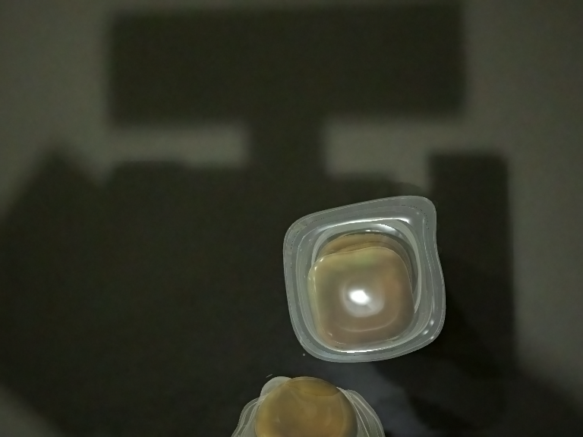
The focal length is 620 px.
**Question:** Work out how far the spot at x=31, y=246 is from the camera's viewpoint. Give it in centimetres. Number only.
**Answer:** 17.9

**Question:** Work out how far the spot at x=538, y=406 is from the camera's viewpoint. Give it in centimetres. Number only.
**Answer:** 16.8

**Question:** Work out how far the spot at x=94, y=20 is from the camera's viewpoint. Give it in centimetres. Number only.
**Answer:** 18.2

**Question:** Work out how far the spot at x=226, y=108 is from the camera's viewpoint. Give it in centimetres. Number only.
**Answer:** 17.8

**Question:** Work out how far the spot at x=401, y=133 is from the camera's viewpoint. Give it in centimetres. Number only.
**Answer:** 17.4

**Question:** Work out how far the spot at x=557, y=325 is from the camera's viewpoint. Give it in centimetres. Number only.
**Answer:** 16.8

